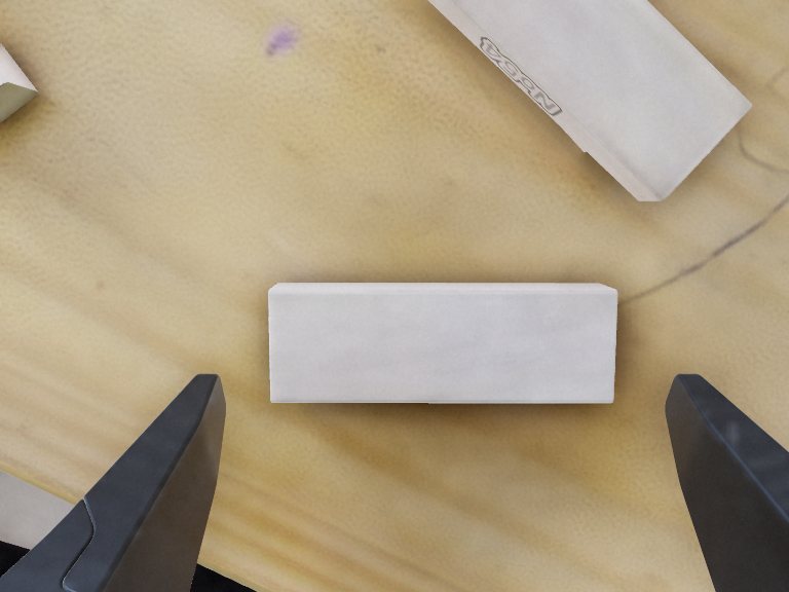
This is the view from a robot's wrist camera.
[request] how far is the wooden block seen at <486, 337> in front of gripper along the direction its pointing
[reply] 1.8 centimetres
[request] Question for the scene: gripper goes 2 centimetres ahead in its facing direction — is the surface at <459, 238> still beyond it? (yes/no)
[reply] yes
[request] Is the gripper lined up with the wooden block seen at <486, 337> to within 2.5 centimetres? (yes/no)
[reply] yes
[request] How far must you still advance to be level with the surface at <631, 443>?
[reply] 1.6 centimetres
